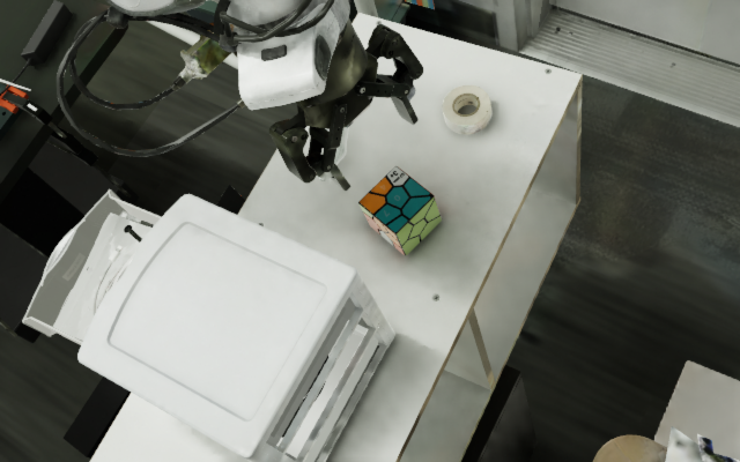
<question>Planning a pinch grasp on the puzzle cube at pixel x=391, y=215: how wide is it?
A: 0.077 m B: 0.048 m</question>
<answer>A</answer>
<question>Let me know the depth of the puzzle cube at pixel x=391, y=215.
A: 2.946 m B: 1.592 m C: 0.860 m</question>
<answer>C</answer>
